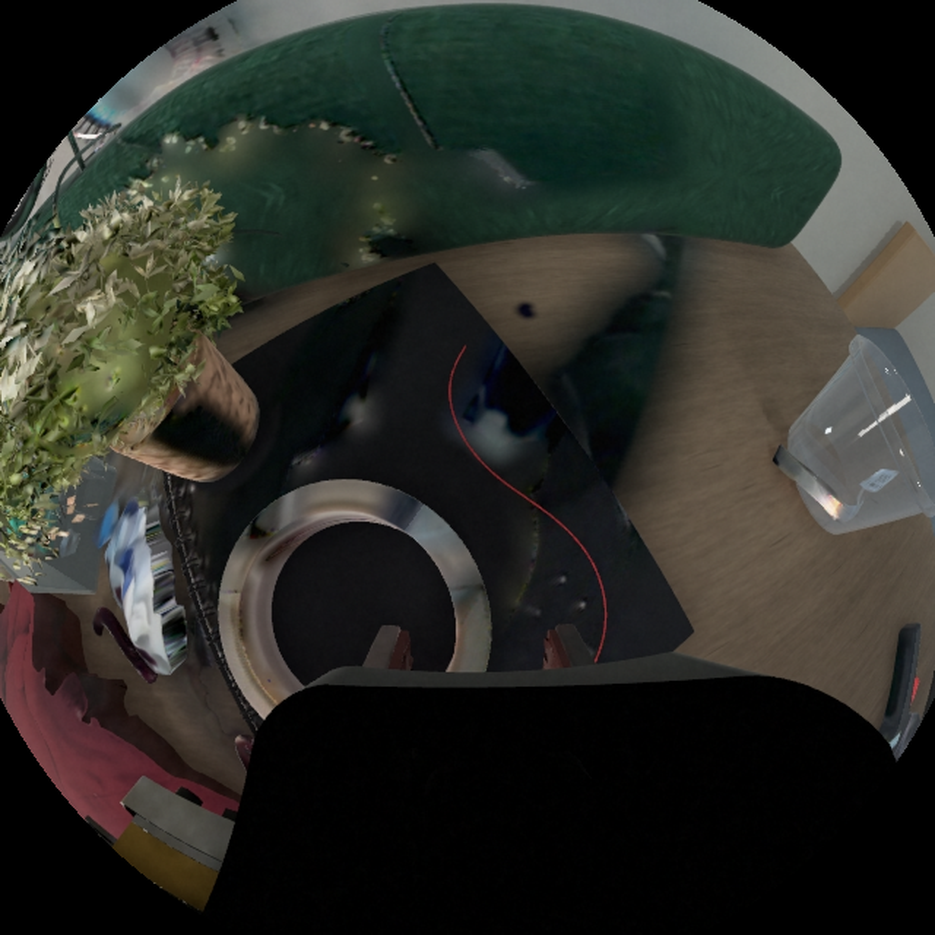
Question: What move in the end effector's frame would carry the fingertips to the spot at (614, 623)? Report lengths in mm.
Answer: 56 right / 15 down / 36 forward

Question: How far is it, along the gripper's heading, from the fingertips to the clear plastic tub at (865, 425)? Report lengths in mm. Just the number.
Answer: 13

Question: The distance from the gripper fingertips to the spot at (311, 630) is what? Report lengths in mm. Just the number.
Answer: 76

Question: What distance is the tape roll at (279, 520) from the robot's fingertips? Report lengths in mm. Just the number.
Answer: 81

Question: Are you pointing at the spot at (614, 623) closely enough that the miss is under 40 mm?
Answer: No.

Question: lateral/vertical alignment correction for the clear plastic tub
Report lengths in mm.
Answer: 186 right / 70 up

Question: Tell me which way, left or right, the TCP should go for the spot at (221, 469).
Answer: left

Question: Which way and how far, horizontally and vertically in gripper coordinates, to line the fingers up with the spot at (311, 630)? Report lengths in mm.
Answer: 65 left / 18 down

